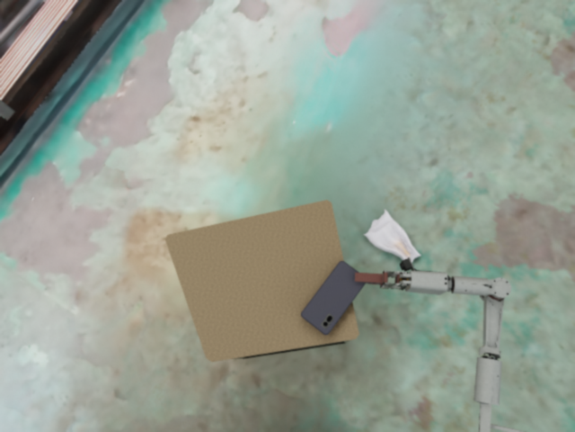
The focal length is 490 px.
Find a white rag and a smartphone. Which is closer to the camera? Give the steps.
White rag: at (392, 233), depth ≈ 171.0 cm
Smartphone: at (328, 307), depth ≈ 113.0 cm
Compare the depths: 113.0 < 171.0
Closer: smartphone
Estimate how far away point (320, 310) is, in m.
1.130
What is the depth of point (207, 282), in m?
1.199
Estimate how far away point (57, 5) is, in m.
1.694
